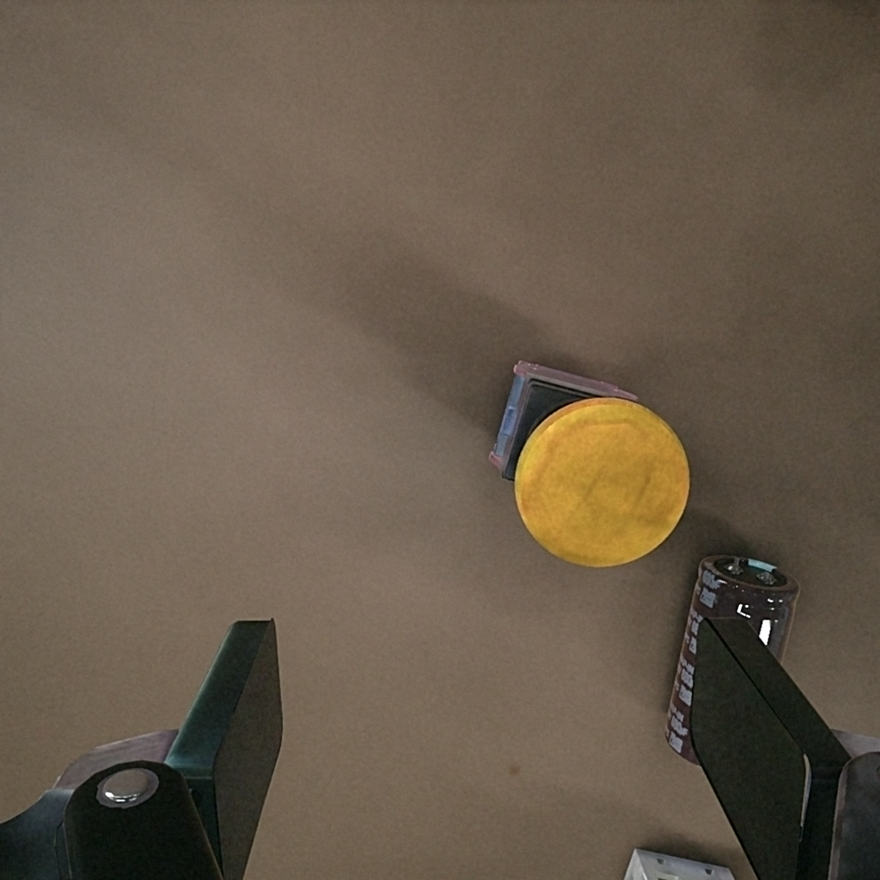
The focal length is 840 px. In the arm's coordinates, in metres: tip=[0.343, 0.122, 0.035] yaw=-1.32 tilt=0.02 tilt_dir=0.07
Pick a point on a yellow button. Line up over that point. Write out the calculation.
Yellow button: at (608, 458)
Spot straight below the gripper: (457, 455)
Error right in the picture ≈ 0.031 m
Error up in the picture ≈ 0.020 m
Picture right, in the arm's axes = (cos(yaw), sin(yaw)) = (cos(-1.32), sin(-1.32)) = (0.248, -0.969)
Picture up, in the arm's axes = (-sin(yaw), cos(yaw)) = (0.969, 0.248)
Move = error right * picture right + error up * picture up = 0.031 * (0.248, -0.969) + 0.020 * (0.969, 0.248) = (0.027, -0.025) m
New position = tip + move = (0.343, 0.122) + (0.027, -0.025) = (0.370, 0.097) m
Length of the move = sqrt(0.027^2 + (-0.025)^2) = 0.037 m
Lined up before the move (within 0.02 m)? 0.037 >= 0.02, so no
